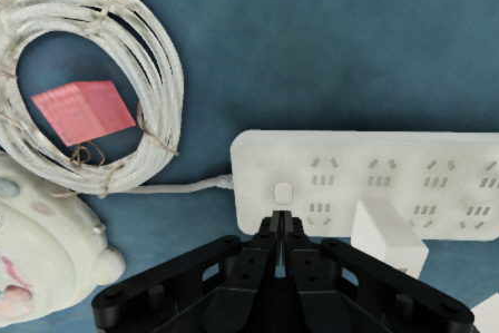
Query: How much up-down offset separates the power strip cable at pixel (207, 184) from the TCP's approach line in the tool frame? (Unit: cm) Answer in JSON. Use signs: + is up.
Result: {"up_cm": 2.3}
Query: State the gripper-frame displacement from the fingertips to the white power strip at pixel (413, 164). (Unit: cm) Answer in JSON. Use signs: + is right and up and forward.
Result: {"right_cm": 9.7, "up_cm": 4.4, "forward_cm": 1.4}
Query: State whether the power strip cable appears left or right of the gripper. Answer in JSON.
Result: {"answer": "left"}
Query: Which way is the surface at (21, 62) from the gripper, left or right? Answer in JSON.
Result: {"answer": "left"}
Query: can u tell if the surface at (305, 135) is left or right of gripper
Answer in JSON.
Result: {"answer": "right"}
